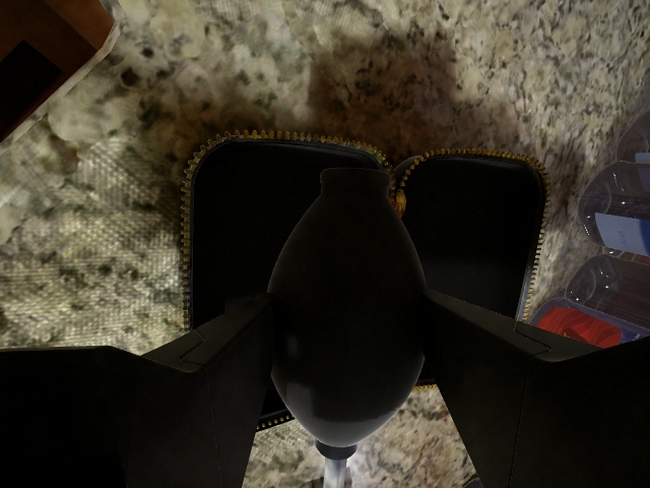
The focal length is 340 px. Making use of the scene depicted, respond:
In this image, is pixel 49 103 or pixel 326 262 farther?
pixel 49 103

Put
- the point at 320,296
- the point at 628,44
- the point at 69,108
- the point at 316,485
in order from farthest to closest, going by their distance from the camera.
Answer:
the point at 628,44 → the point at 316,485 → the point at 69,108 → the point at 320,296

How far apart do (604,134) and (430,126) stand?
18.5cm

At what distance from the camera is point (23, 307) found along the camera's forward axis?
141 mm

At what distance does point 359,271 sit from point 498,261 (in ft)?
0.578

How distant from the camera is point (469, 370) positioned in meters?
0.073

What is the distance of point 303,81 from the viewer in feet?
0.549

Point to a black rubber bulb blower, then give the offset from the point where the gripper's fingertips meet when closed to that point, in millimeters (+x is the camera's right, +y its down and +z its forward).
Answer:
(371, 278), offset (7, -11, -17)

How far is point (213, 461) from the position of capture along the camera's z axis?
0.058 m

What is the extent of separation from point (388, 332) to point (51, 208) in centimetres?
13.9

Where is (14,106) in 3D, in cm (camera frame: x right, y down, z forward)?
(-61.2, -27.1, 67.9)

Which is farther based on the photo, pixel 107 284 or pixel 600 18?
pixel 600 18

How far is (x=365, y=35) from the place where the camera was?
175 millimetres

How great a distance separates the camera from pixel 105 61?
0.447 ft

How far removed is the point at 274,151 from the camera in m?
0.163

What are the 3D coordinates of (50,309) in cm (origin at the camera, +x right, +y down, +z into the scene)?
(-11.6, 2.8, 14.5)

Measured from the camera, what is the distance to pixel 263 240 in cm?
17.5

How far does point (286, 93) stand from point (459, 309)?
13.1 cm
